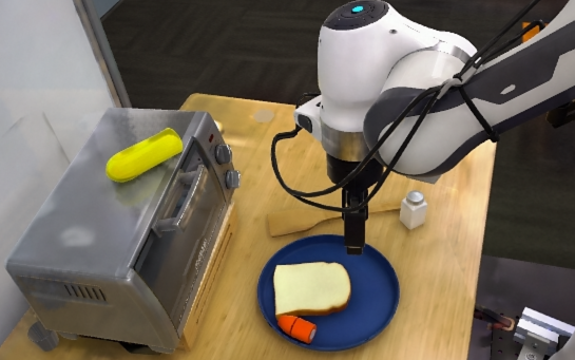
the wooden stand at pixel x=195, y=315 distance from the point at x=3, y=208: 0.402 metres
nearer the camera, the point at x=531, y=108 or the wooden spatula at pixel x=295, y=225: the point at x=531, y=108
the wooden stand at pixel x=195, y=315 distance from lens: 0.947 metres
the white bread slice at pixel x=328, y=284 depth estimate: 0.995 metres
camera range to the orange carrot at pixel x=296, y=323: 0.925 metres
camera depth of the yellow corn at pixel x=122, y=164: 0.863 metres
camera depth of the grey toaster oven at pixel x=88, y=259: 0.782 metres
